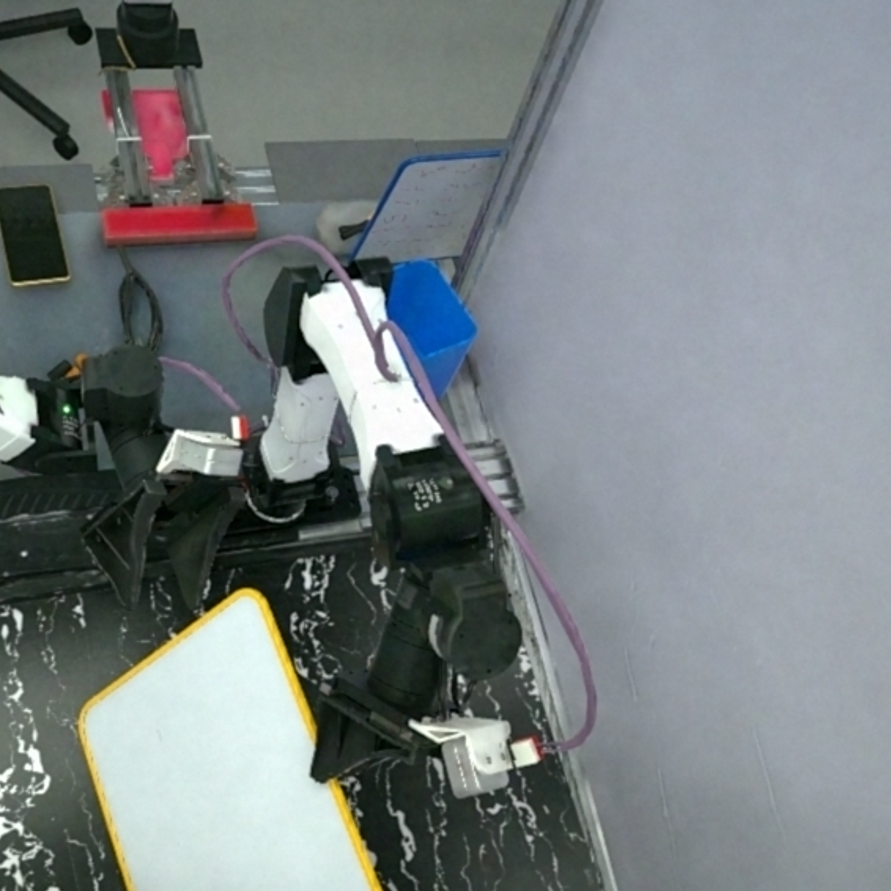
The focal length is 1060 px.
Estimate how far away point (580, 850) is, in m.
1.19
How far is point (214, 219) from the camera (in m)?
1.43
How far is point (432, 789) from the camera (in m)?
1.18
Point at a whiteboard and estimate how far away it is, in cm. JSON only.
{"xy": [238, 831], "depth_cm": 91.7}
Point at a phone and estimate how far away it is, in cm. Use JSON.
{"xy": [24, 241], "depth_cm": 136.0}
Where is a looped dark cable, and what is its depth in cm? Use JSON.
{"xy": [158, 325], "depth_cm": 133.0}
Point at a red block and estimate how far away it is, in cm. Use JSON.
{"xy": [183, 219], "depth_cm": 141.6}
